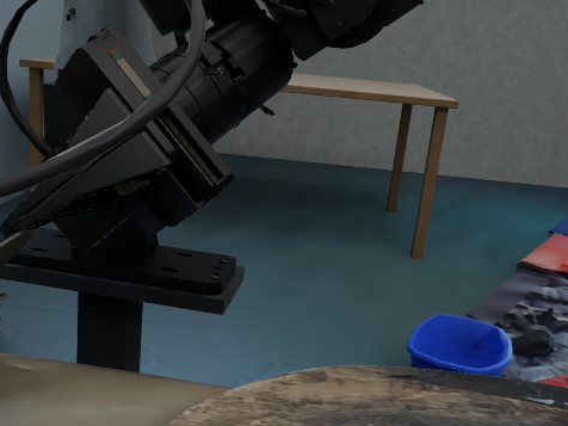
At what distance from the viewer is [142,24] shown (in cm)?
47.3

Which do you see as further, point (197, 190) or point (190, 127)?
point (197, 190)

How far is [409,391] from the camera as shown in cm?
37.0

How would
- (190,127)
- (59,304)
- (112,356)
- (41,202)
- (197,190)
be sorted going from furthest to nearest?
1. (59,304)
2. (112,356)
3. (197,190)
4. (190,127)
5. (41,202)

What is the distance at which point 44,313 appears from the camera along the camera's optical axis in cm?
199.9

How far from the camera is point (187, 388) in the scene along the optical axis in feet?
1.224

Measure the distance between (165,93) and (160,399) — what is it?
0.664 feet

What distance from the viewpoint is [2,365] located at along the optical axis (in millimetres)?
373

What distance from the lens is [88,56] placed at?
319 millimetres

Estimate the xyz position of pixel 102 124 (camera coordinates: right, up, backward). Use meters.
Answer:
(-0.087, 0.042, -0.315)

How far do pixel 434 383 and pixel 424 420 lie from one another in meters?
0.043

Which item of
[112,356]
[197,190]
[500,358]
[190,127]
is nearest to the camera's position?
[190,127]

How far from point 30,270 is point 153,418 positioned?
227mm

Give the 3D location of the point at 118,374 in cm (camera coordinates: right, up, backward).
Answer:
(-9.6, -9.4, -37.9)

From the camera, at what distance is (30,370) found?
14.64 inches

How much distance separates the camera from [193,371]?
1760 mm

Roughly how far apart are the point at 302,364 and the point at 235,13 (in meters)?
1.556

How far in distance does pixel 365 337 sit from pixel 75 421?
182.1 cm

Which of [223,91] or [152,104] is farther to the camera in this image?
[223,91]

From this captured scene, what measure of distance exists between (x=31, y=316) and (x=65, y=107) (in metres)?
1.664

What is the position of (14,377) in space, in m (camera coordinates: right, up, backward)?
(-0.151, -0.092, -0.363)

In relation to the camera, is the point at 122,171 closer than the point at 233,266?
Yes

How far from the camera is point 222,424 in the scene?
12.54 inches
